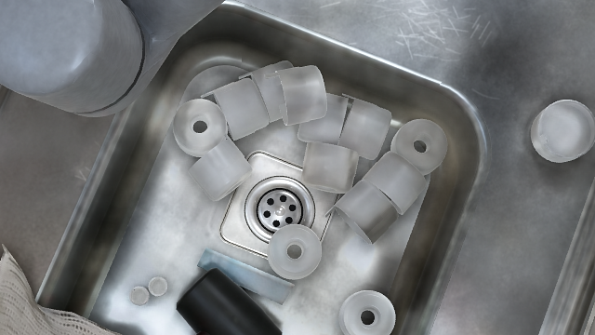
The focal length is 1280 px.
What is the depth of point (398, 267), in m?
1.272
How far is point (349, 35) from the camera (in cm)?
118.8
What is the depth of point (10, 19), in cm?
62.7
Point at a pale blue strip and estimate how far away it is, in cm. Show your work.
Location: (225, 263)
Opposite edges: (201, 255), (288, 294)
Span in the image = sqrt((288 - 201)^2 + (294 - 255)^2) = 95 px
Real span: about 9.4 cm
Depth = focal length * real span / span in the image = 1280 * 9.4 / 95 = 126.7 cm
